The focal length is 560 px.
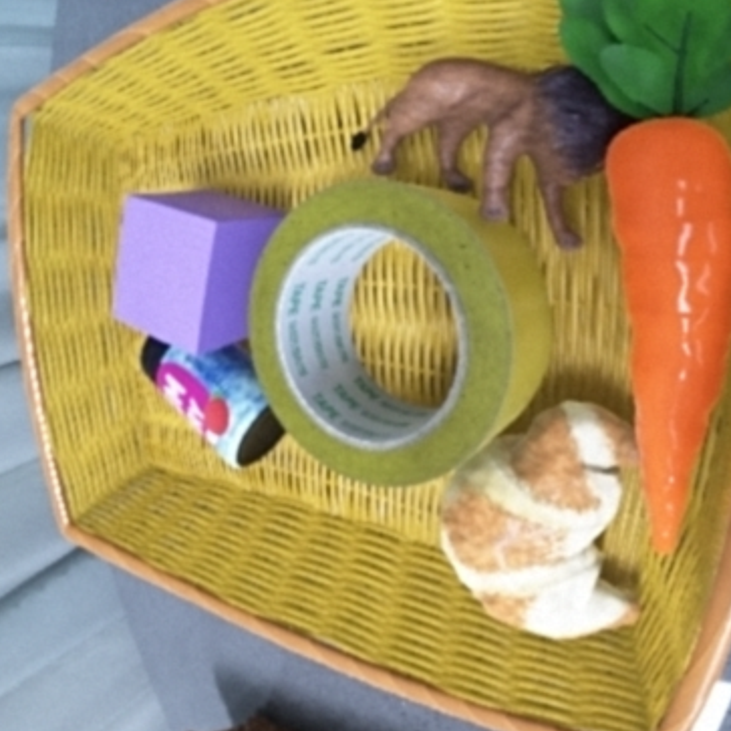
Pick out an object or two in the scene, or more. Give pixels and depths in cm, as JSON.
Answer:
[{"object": "toy lion", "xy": [568, 133], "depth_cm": 14.8}, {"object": "toy carrot", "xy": [661, 208], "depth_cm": 12.6}, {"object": "yellow tape", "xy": [361, 411], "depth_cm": 22.1}]

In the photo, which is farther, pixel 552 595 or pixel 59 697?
pixel 59 697

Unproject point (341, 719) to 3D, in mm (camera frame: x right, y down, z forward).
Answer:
(-24, 245, 334)

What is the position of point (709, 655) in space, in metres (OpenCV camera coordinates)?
(0.103, 0.086, 0.127)

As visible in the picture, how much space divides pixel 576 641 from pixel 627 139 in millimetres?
190

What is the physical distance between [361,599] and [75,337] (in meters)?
0.224

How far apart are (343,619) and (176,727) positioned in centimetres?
45.1

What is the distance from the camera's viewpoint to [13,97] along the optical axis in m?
0.386

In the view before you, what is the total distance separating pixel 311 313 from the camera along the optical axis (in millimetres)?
223

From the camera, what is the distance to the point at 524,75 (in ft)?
0.521

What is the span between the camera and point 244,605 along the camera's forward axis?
258 mm

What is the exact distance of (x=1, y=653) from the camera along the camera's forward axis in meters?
0.378

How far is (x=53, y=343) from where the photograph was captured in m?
0.296

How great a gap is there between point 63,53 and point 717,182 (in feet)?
1.505

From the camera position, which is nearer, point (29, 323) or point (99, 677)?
point (29, 323)

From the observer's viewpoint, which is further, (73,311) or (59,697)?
(59,697)

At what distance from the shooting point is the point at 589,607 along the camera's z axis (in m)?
0.181

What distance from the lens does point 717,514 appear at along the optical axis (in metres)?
0.146
